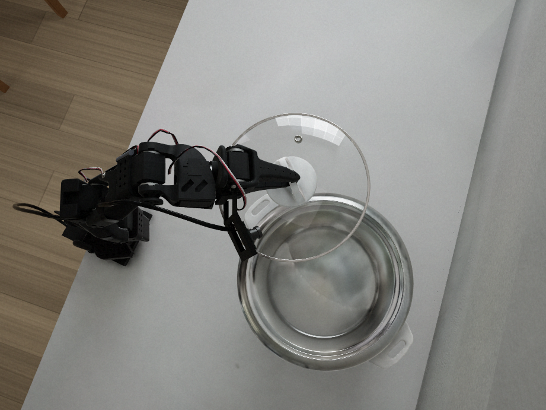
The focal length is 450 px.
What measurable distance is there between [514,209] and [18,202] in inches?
63.98

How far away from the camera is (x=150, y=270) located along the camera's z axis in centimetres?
78.3

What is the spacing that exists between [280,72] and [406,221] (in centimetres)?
36.0

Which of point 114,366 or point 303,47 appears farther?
point 303,47

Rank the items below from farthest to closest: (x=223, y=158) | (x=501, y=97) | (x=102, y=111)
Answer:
(x=102, y=111)
(x=501, y=97)
(x=223, y=158)

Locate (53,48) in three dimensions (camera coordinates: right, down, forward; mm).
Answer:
(-856, -610, 1755)

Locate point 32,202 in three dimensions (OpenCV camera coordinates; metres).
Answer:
(-0.863, -0.011, 1.622)

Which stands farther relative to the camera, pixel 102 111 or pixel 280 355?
pixel 102 111

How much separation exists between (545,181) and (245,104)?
52.4 centimetres

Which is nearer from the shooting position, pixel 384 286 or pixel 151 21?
pixel 384 286

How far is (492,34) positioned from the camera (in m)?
0.825

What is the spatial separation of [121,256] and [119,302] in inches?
3.22

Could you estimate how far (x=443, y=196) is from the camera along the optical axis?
2.519ft

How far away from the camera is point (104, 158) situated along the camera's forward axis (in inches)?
64.40

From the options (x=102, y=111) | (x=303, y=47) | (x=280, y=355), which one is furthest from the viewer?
(x=102, y=111)

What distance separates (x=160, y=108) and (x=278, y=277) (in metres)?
0.404

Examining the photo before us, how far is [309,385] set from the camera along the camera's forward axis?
28.38 inches

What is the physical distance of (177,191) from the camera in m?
0.455

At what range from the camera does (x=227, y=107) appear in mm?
838

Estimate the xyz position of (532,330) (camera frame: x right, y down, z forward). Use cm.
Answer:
(24.0, 11.6, 41.3)

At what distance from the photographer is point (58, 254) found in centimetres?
157.1

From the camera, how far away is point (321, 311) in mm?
658

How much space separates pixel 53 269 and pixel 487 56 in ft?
4.781
